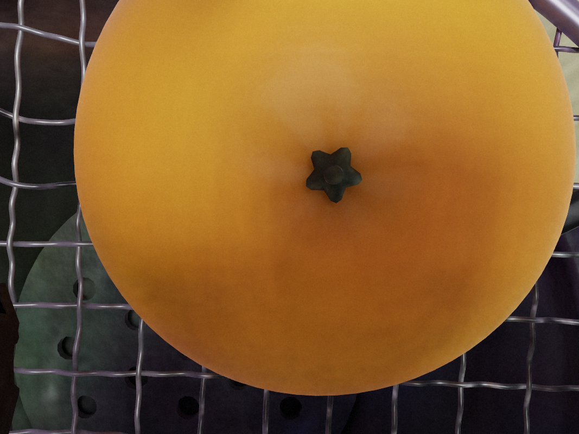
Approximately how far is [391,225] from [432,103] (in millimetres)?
14

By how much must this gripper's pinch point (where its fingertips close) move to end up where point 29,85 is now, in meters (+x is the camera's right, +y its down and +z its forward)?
(-0.081, -0.054, 0.091)

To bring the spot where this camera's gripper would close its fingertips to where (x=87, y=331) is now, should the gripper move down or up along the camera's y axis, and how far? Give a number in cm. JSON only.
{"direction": "down", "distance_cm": 2.6}

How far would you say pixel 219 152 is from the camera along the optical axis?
6.7 cm

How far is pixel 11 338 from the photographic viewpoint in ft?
0.296

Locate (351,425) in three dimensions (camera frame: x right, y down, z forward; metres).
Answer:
(0.022, 0.074, 0.214)

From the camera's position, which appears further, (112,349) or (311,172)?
(112,349)

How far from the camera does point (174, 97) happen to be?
6.9 centimetres

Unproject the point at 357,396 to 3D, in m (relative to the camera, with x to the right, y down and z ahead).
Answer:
(0.024, 0.064, 0.215)

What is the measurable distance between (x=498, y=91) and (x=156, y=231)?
1.71 inches

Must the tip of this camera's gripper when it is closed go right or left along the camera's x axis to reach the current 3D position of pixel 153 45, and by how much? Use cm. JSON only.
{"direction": "left", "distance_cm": 1.9}

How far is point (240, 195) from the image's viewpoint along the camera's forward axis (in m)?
0.068

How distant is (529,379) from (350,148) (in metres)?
0.088

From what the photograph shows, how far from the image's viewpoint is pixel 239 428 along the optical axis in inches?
8.39

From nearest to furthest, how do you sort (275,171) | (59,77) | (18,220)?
(275,171), (59,77), (18,220)

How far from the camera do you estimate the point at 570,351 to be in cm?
15.7

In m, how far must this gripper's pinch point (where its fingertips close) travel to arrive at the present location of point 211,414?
0.138

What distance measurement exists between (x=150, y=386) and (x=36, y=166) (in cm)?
8.5

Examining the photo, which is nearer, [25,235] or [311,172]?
[311,172]

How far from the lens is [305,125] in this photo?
0.066 metres

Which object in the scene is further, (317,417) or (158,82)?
(317,417)

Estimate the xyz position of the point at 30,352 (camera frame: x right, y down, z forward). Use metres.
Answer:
(-0.091, 0.048, 0.213)

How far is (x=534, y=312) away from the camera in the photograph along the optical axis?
0.421 ft

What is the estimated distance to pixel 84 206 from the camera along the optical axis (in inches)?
3.29

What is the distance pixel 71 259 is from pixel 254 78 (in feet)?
0.546

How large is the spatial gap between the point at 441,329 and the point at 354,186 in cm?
2.3

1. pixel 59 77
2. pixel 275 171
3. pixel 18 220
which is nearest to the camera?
pixel 275 171
